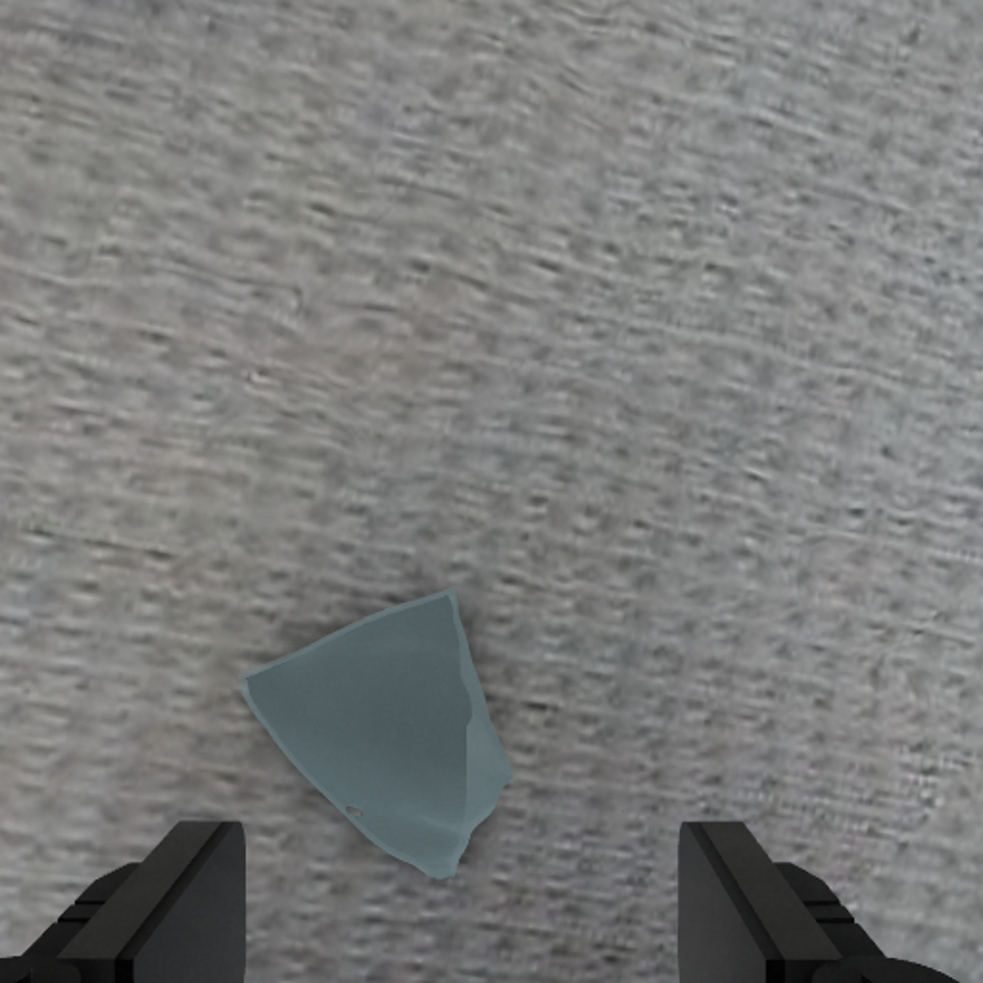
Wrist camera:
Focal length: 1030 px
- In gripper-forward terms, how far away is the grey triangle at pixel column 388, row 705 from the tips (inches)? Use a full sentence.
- The fingertips would come level with the grey triangle at pixel column 388, row 705 after a forward move of 2.5 in.
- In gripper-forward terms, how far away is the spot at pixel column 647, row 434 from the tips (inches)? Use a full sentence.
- The fingertips would come level with the spot at pixel column 647, row 434 after a forward move of 3.9 in.
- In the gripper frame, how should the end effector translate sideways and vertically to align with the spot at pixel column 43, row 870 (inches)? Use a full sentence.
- Aligning the claw with the spot at pixel column 43, row 870 in the gripper frame takes 3.2 in left and 1.0 in down.
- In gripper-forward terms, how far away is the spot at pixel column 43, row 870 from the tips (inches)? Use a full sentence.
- The fingertips would come level with the spot at pixel column 43, row 870 after a forward move of 3.0 in.
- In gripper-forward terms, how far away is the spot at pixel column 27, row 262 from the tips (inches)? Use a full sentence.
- The fingertips would come level with the spot at pixel column 27, row 262 after a forward move of 3.1 in.
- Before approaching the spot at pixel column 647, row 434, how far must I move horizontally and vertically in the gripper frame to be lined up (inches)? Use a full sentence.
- In the gripper's frame, pointing the fingers straight at the spot at pixel column 647, row 434 calls for a shift of 1.4 in right and 2.3 in up.
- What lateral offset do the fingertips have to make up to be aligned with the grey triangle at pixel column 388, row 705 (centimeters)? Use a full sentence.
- Seen from the wrist camera, the grey triangle at pixel column 388, row 705 is offset from the fingertips by 1.5 cm left.
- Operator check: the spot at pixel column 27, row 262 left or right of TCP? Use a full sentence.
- To bring the tool in line with the spot at pixel column 27, row 262, nudge it left.
